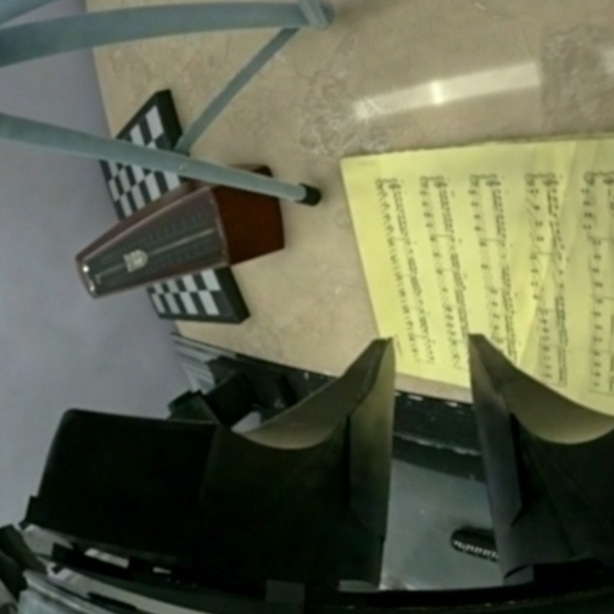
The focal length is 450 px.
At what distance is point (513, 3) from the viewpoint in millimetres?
203

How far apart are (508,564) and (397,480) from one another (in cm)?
49.8

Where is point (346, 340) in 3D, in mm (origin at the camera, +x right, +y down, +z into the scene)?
(41, 35, 474)

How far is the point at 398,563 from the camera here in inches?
27.94

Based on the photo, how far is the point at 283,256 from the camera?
48.4cm

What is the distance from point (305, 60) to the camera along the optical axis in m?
0.340

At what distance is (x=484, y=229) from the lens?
11.41 inches

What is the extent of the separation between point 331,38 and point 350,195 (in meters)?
0.132

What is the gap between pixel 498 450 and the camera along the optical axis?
0.084 meters

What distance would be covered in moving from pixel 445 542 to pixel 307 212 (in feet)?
1.587

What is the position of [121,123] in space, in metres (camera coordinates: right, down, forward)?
(-0.322, -0.282, 0.660)

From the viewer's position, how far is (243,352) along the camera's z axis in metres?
0.674

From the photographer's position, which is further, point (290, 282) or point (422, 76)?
point (290, 282)

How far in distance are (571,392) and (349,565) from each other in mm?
296

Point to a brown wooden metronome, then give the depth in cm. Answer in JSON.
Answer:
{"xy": [255, 222], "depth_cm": 43.5}

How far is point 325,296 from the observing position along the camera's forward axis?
0.463m

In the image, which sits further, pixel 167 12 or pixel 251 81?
pixel 251 81

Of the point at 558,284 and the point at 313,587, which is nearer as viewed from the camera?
the point at 313,587
